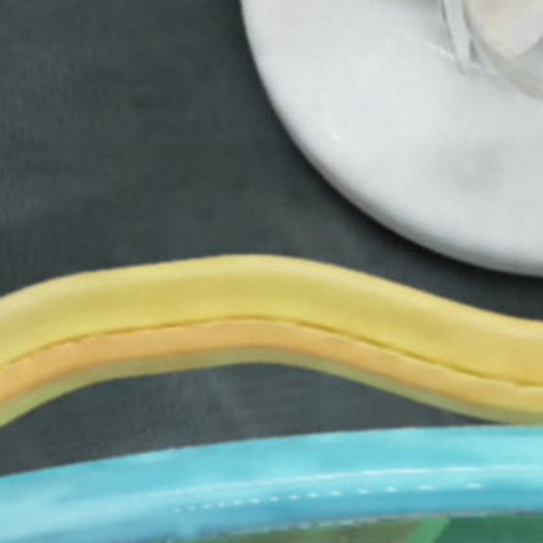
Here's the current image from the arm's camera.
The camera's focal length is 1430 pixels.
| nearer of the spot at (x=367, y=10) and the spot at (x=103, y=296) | the spot at (x=103, y=296) |
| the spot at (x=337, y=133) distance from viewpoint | 11.6 in |
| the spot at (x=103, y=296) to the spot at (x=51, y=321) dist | 0.3 in |
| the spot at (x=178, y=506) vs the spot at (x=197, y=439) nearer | the spot at (x=178, y=506) |
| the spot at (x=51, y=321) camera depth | 6.6 in |
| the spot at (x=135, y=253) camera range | 12.0 in |
